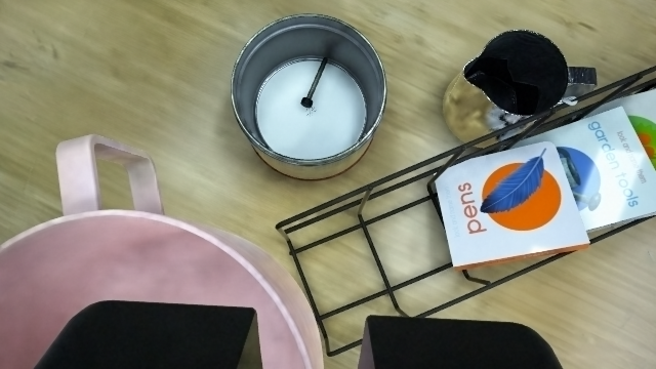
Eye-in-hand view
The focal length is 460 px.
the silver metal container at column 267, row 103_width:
12 cm
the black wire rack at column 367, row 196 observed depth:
31 cm
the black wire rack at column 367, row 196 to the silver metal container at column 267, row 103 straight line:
14 cm
